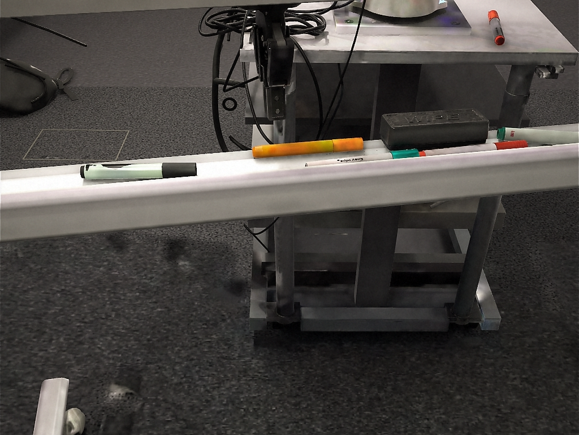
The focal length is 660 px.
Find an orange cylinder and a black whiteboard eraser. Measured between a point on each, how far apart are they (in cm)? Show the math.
Orange cylinder: pixel (322, 145), depth ≈ 82.0 cm
Black whiteboard eraser: pixel (452, 129), depth ≈ 80.7 cm
Difference in the image plane ≈ 15.9 cm
Depth difference = 82.0 - 80.7 = 1.3 cm
Distance = √(difference in the image plane² + depth difference²) = √(15.9² + 1.3²) = 16.0 cm
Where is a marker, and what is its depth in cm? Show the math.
Location: (88, 171)
Edges: (80, 172), (161, 170)
Span in the image = √((161 - 80)² + (172 - 170)²) = 81 px
Physical span ≈ 9.4 cm
Distance = focal length · physical span / span in the image = 660 · 9.4 / 81 = 76.6 cm
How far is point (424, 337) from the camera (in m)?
1.630
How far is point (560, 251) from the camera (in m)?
1.909
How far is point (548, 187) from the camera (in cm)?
81.3
